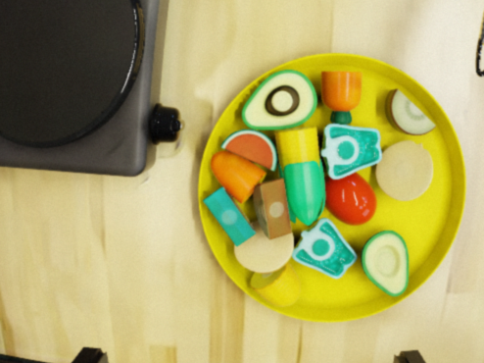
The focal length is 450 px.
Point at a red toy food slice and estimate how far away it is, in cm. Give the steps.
Position in the image: (249, 149)
Edge pixels: (229, 134), (277, 156)
Span in the image = sqrt((277 - 229)^2 + (156 - 134)^2) = 53 px
Real span: about 4.5 cm
Distance from the camera = focal length * real span / span in the image = 450 * 4.5 / 53 = 38.2 cm
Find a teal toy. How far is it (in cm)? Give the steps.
Position in the image: (321, 240)
Edge pixels: (308, 266), (340, 234)
Span in the image = sqrt((340 - 308)^2 + (266 - 234)^2) = 45 px
Real span: about 4.2 cm
Distance from the camera = focal length * real span / span in the image = 450 * 4.2 / 45 = 42.0 cm
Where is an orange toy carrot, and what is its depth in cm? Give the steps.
Position in the image: (345, 90)
Edge pixels: (341, 70), (341, 124)
Span in the image = 124 - 70 = 54 px
Real span: about 4.6 cm
Distance from the camera = focal length * real span / span in the image = 450 * 4.6 / 54 = 38.3 cm
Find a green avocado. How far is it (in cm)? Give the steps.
Position in the image: (292, 99)
Edge pixels: (256, 129), (307, 78)
Span in the image = sqrt((307 - 256)^2 + (129 - 78)^2) = 72 px
Real span: about 6.1 cm
Distance from the camera = focal length * real span / span in the image = 450 * 6.1 / 72 = 38.1 cm
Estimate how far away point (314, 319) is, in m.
0.42
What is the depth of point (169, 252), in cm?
42.6
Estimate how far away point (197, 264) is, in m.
0.43
